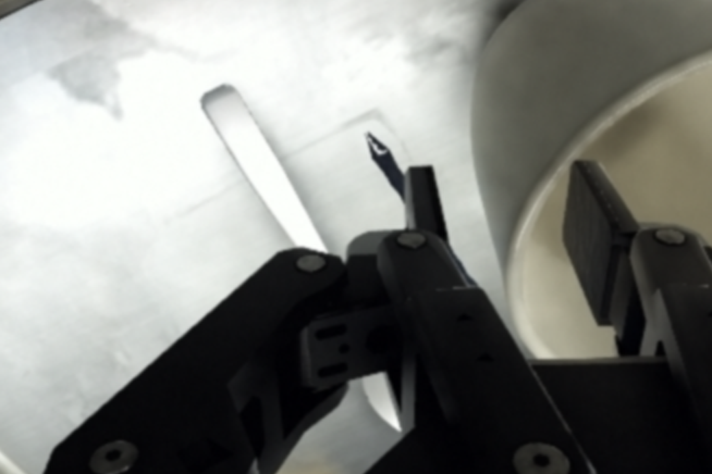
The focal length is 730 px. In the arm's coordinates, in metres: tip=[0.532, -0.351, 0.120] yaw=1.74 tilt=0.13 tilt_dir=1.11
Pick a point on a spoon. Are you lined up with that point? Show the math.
Spoon: at (254, 158)
Spot straight below the gripper: (473, 151)
Error right in the image ≈ -0.059 m
Error up in the image ≈ -0.014 m
Image right, in the arm's axes = (cos(yaw), sin(yaw)) = (cos(1.74), sin(1.74)) = (-0.168, 0.986)
Image up, in the arm's axes = (-sin(yaw), cos(yaw)) = (-0.986, -0.168)
Move = error right × image right + error up × image up = -0.059 × (-0.168, 0.986) + (-0.014) × (-0.986, -0.168) = (0.024, -0.056) m
Goal = tip + move = (0.532, -0.351) + (0.024, -0.056) = (0.556, -0.407) m
Distance to move = √(0.024² + (-0.056)²) = 0.061 m
Lined up (within 0.02 m)? 0.061 ≥ 0.02, so no
